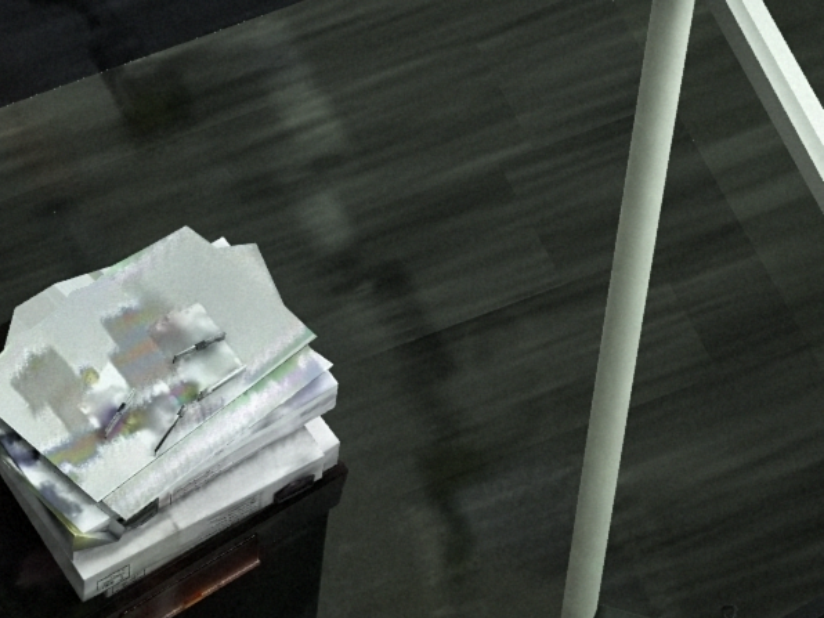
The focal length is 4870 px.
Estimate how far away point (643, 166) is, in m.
3.970
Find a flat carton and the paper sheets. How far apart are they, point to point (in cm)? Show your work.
Flat carton: at (197, 509), depth ≈ 487.8 cm
Paper sheets: at (166, 376), depth ≈ 487.5 cm
Difference in the image plane ≈ 13.6 cm
Depth difference = 487.8 - 487.5 = 0.3 cm
Total distance = √(difference in the image plane² + depth difference²) = √(13.6² + 0.3²) = 13.6 cm
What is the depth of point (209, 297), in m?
4.920
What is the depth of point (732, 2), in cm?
365.9
